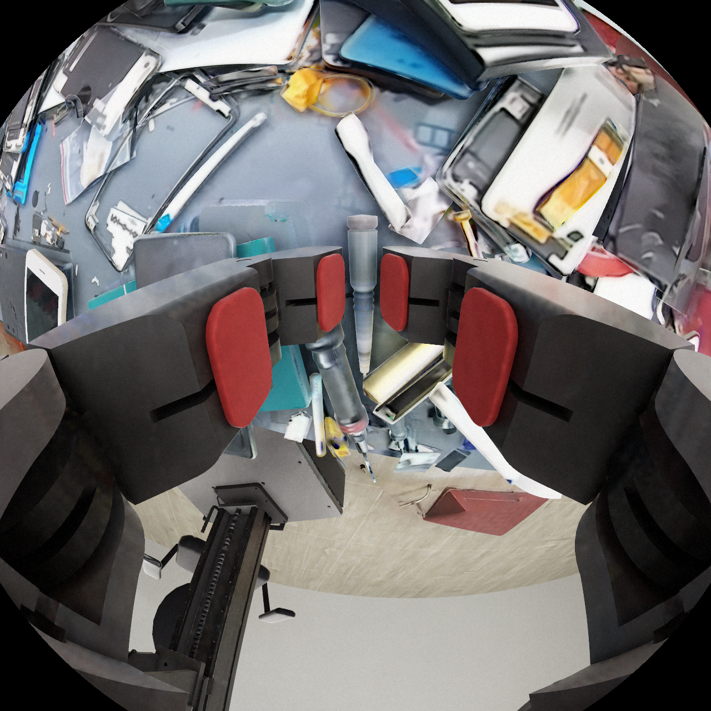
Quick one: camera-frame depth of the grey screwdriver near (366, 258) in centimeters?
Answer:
14.6 cm
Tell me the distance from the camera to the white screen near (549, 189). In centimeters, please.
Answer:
12.0 cm
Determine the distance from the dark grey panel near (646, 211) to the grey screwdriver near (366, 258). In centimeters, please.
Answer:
19.4 cm
